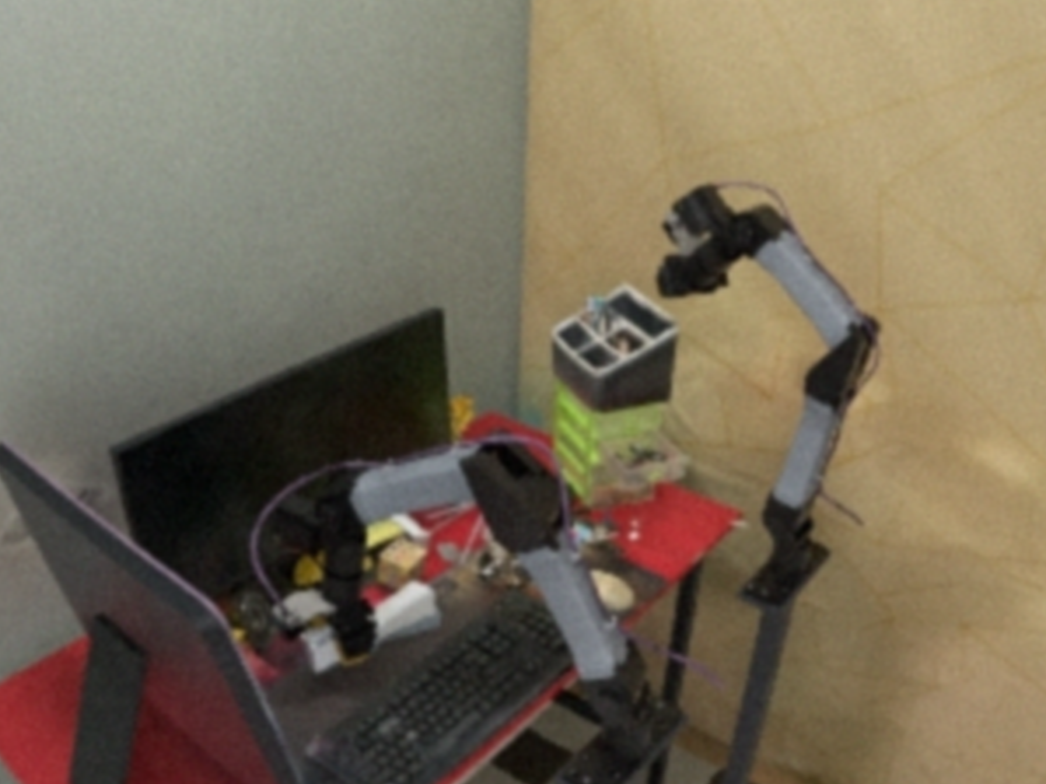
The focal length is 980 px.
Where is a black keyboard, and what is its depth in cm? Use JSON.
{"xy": [404, 715], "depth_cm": 125.5}
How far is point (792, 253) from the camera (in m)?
1.370
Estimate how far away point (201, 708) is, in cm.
104.9
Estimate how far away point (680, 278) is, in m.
1.528
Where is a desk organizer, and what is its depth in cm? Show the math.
Position in the image: (648, 379)
Opposite edges: (553, 348), (674, 348)
Apparent span = 674 − 553 = 121 px
Physical span ≈ 21.7 cm
Depth = focal length × physical span ÷ apparent span = 980 × 21.7 ÷ 121 = 175.8 cm
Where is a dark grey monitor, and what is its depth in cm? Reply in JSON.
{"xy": [197, 684], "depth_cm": 98.5}
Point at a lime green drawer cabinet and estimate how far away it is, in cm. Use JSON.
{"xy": [596, 453], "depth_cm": 172.3}
